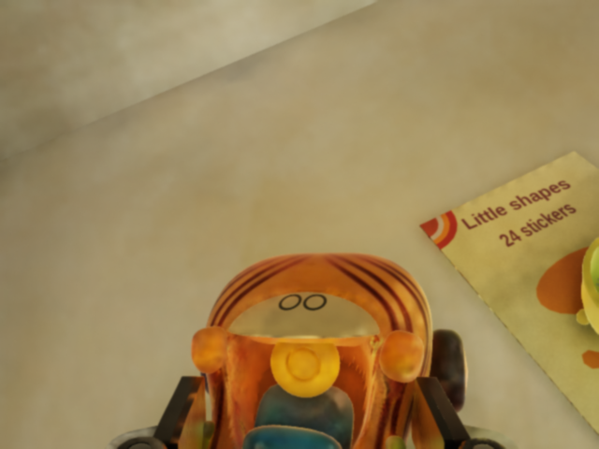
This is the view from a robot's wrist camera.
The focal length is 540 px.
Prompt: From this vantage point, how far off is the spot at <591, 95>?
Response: 13.6 inches.

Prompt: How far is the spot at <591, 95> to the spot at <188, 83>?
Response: 11.5 inches.

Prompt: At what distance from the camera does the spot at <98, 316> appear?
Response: 11.8 inches.

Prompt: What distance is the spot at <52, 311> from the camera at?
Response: 12.1 inches.

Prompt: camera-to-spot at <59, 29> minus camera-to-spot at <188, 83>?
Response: -2.5 inches.

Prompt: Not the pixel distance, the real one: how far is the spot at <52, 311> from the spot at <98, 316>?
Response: 1.2 inches.

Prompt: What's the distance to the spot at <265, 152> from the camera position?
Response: 14.4 inches.

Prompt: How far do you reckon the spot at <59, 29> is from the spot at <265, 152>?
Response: 6.6 inches.

